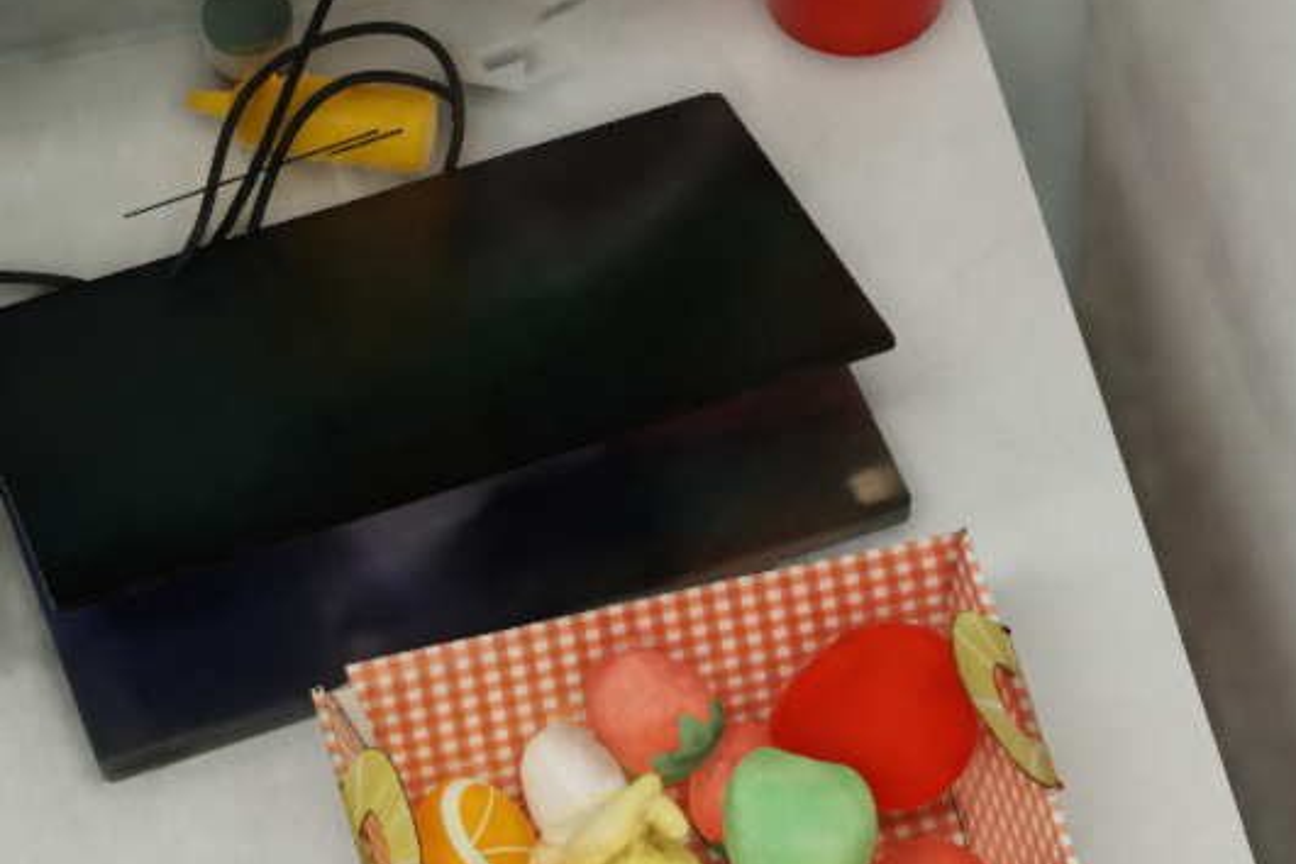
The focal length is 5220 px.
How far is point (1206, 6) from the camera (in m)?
2.19
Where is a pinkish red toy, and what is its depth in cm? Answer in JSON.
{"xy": [650, 706], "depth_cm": 204.7}
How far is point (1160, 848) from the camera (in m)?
2.12
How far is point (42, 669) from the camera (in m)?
2.17
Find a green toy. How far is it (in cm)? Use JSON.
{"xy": [794, 811], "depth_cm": 200.8}
